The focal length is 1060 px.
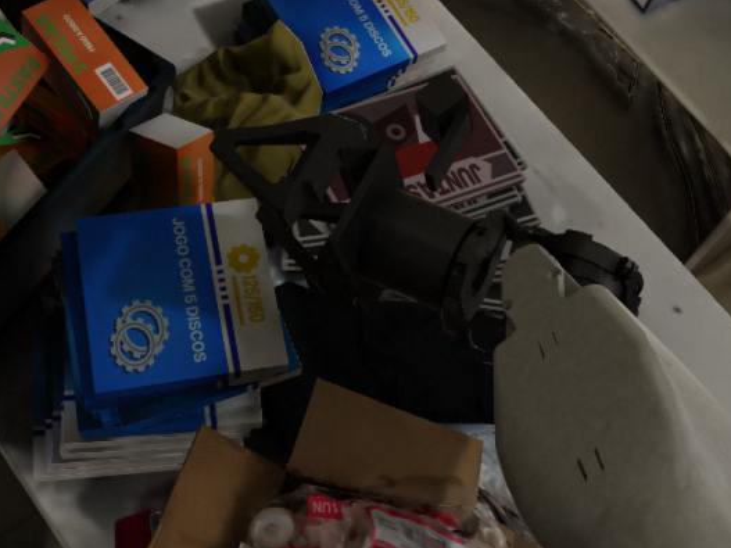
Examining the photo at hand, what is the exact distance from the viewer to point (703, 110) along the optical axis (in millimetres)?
1503

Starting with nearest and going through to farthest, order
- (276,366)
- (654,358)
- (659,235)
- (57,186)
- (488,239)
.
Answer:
(654,358) → (488,239) → (276,366) → (57,186) → (659,235)

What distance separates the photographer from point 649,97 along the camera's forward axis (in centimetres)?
195.4

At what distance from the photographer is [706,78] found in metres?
1.531

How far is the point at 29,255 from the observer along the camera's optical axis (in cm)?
81.5

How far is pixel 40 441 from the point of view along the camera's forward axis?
78.2 centimetres

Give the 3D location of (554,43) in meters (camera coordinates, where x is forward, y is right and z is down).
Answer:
(1.981, 0.354, -0.432)

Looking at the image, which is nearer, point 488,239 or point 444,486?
point 488,239

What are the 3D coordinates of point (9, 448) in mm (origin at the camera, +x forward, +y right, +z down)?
(815, -274, 134)

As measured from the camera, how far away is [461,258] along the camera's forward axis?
575mm

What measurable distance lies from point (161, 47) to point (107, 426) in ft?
1.436

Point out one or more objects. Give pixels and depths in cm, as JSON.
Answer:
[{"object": "flat parts box", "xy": [181, 275], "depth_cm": 70.9}, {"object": "small cardboard box", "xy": [373, 440], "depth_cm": 63.5}]

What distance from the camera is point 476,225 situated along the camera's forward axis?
0.586 m

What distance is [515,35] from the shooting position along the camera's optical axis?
6.488 ft

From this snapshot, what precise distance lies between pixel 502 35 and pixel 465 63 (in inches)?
38.21

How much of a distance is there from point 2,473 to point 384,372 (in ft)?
2.234

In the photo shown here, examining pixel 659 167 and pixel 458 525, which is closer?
pixel 458 525

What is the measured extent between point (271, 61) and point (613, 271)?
0.454 m
